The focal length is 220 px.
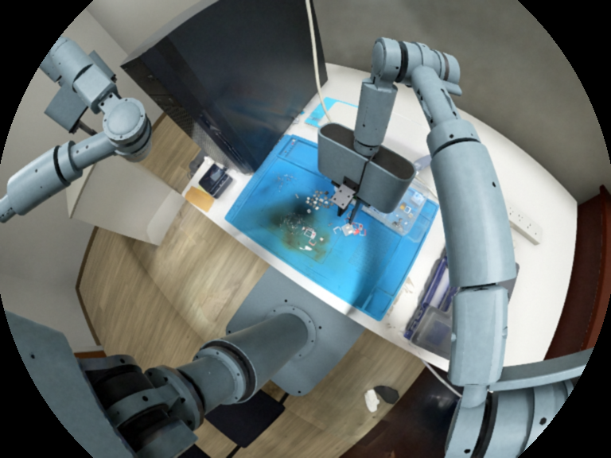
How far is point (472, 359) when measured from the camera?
0.09 meters

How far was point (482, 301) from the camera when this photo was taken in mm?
94

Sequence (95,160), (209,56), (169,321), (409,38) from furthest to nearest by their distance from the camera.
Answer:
(169,321) → (409,38) → (209,56) → (95,160)

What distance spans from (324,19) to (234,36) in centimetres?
44.2

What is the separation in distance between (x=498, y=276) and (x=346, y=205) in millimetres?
255

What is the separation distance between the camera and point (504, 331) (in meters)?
0.08

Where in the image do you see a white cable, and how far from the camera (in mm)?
(309, 20), 279 mm

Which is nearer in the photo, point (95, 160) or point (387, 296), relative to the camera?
point (95, 160)

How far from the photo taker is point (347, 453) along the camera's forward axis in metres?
0.82

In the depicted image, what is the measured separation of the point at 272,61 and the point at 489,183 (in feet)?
1.58

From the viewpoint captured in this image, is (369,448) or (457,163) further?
(369,448)

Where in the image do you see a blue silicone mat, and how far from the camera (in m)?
[377,284], 0.421 m

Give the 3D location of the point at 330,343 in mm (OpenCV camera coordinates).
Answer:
(104, 476, 807)

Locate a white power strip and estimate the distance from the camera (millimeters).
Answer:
(521,220), 349 millimeters

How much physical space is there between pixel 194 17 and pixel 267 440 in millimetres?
1980

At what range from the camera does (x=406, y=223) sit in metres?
0.43

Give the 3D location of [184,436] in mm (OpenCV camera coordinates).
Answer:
(-147, 252, 143)

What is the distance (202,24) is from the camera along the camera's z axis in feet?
0.66

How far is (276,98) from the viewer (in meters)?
0.46

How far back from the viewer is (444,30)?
0.30 m
